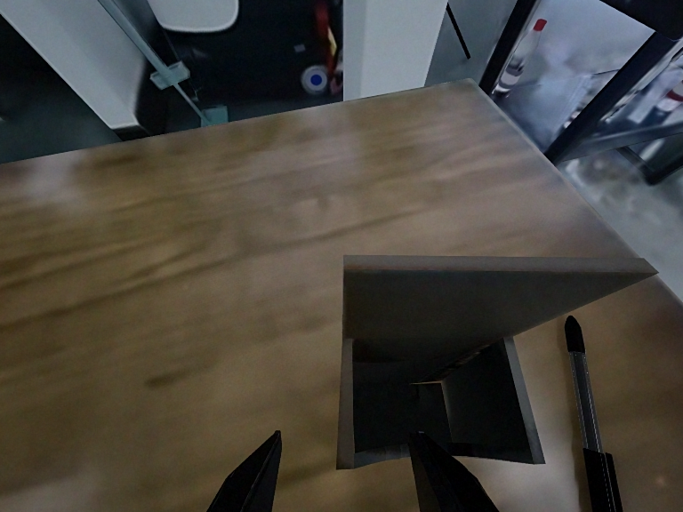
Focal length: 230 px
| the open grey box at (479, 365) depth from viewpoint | 0.13 meters |
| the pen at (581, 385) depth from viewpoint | 0.18 meters |
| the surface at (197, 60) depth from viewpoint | 0.88 meters |
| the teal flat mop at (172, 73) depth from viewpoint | 0.77 meters |
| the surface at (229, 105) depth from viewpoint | 1.03 meters |
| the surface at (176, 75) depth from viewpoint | 0.78 meters |
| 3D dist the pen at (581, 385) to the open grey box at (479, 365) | 0.12 meters |
